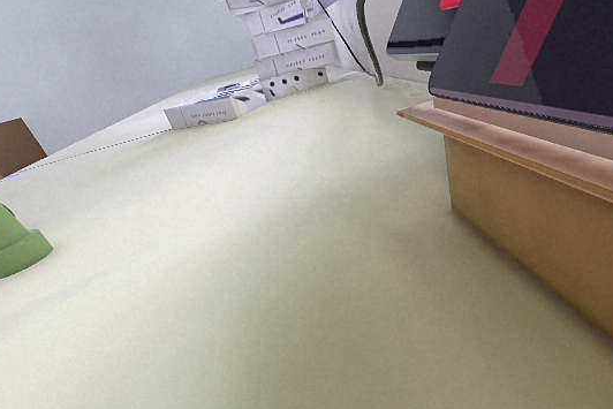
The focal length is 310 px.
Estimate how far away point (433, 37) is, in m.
0.129
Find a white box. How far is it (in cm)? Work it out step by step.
Location: (217, 106)
Endpoints: (167, 117), (264, 97)
Apparent size = sqrt((264 - 167)^2 + (117 - 97)^2) = 99 px
Physical size ≈ 16.0 cm
Depth = focal length * physical size / apparent size = 310 * 16.0 / 99 = 50.1 cm
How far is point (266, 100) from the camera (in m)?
0.550
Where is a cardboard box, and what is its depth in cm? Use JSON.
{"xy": [597, 216], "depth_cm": 6.7}
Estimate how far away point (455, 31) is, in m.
0.101
